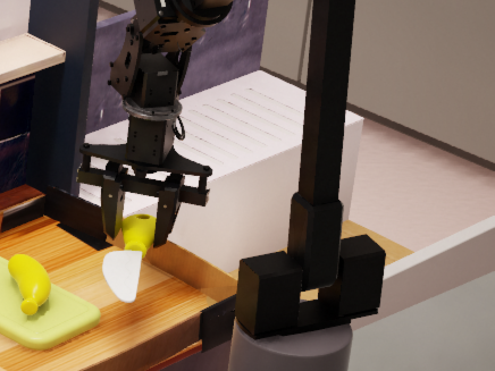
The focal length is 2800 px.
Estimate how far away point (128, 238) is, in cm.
212.4
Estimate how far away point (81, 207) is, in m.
2.23
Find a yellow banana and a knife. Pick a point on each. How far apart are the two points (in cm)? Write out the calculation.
Yellow banana: at (40, 289), depth: about 208.6 cm
Knife: at (133, 228), depth: about 213.5 cm
Offset across the image: about 8.2 cm
Depth offset = 213.5 - 208.6 = 4.9 cm
Total distance = sqrt(offset across the image^2 + depth offset^2) = sqrt(8.2^2 + 4.9^2) = 9.6 cm
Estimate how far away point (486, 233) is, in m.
2.36
